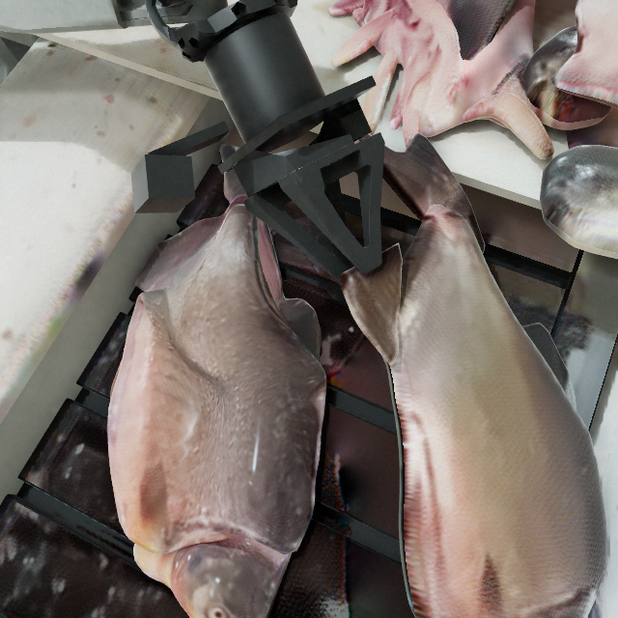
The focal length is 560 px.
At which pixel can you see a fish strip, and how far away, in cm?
[351, 50], 45.3 cm

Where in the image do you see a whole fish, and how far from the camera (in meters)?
[486,543], 0.354 meters

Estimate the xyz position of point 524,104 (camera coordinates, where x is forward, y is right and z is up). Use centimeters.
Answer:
(40.1, 15.5, 14.7)

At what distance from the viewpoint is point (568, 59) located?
1.263 feet

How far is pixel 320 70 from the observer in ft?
1.526

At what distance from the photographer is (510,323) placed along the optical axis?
39.1 cm

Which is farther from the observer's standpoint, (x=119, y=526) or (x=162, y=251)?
(x=162, y=251)

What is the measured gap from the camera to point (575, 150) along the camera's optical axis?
0.366 meters

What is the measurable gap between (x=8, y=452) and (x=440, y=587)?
352 millimetres

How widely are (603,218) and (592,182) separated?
0.078ft

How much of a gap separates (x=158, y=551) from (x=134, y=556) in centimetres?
2.4

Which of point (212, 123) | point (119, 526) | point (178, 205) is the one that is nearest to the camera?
point (178, 205)

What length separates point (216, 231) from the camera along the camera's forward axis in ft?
1.778

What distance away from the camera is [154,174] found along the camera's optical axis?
0.930 feet

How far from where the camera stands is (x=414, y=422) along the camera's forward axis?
35.4cm

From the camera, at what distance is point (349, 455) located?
1.517 ft

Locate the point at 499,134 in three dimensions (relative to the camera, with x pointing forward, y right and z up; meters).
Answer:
(0.425, 0.145, 0.133)

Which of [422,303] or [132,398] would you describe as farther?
[132,398]

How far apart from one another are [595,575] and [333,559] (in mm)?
188
